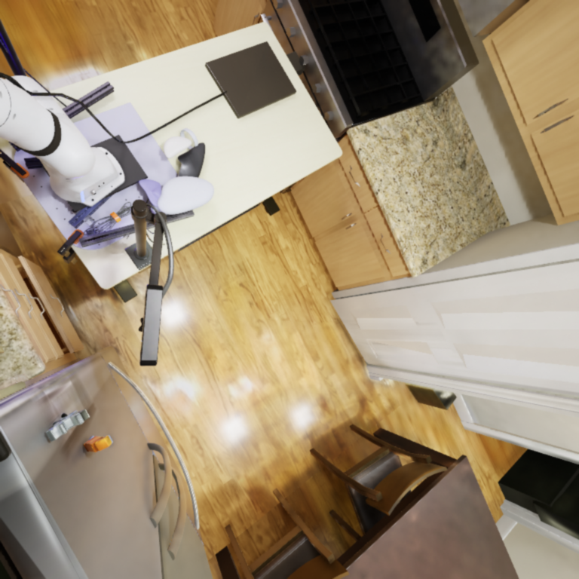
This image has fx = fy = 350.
Which has the larger depth value, the handheld controller at pixel (x=171, y=148) or the chair at pixel (x=314, y=562)?
chair
what depth is the large white ellipsoid at pixel (x=166, y=200) at
In m, please.
1.24
How far off is the spot at (x=35, y=84) from whoever took this picture? In m, please.
0.82
Camera-to-spot at (x=38, y=511) range? In m, please.
0.39
depth from camera for the spot at (x=231, y=62)
In m, please.
1.48
Estimate the distance between the camera and the spot at (x=137, y=298). In m, please.
2.04
Can you tell if the spot at (x=331, y=78) is more than 2.4 metres away from the camera? Reply YES or NO.
NO
